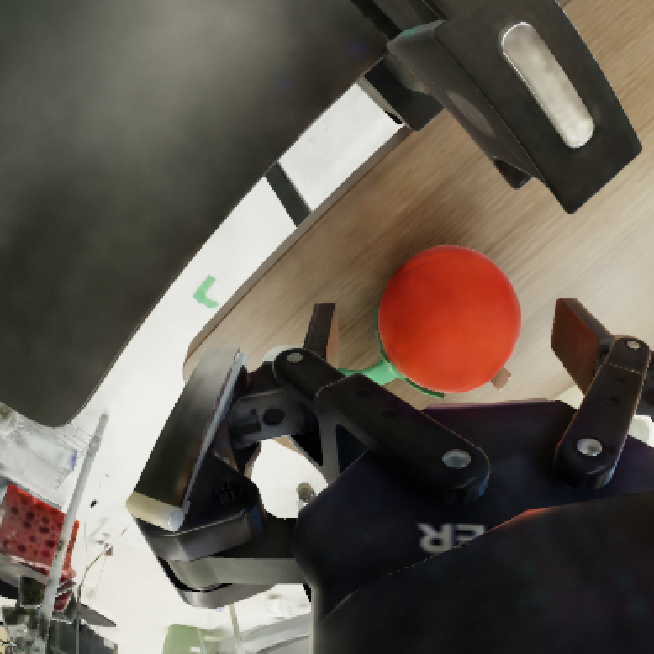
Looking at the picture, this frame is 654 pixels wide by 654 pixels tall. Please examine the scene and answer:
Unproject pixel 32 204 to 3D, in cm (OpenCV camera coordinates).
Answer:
(-7.3, -2.8, 9.1)

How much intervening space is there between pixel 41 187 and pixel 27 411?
0.078 meters

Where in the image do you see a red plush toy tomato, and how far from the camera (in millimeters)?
(453, 332), 140 millimeters

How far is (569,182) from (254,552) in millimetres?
78

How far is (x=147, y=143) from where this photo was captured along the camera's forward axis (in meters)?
0.087

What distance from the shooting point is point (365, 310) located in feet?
0.628

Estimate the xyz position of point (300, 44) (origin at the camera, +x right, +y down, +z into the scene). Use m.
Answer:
(-0.007, -0.056, 0.078)

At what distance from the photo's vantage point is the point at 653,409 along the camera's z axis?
10.7cm

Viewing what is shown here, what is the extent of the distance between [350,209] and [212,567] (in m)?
0.131

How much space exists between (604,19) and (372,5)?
0.138 m

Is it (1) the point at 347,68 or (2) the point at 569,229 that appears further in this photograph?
(2) the point at 569,229

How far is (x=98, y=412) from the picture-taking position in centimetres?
117.7

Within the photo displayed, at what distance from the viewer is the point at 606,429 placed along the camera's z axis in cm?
7.3

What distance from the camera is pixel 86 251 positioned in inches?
3.91

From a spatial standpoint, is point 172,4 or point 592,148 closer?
point 592,148

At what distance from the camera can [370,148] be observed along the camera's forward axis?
0.825 metres

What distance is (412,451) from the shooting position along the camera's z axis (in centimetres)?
7.6

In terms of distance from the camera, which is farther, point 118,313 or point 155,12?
point 118,313
